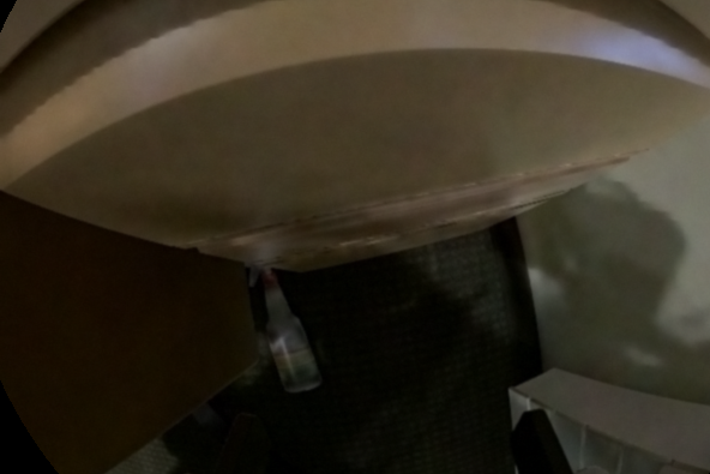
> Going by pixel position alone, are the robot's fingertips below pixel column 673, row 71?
yes
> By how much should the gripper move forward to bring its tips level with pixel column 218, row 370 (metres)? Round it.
0.17
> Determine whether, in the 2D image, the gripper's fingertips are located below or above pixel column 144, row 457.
above
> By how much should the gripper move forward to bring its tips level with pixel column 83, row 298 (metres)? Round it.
0.03
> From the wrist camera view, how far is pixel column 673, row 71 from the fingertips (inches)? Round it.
6
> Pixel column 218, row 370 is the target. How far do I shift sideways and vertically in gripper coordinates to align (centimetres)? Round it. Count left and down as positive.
(22, 19)
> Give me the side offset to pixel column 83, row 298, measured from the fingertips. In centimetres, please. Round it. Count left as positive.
22
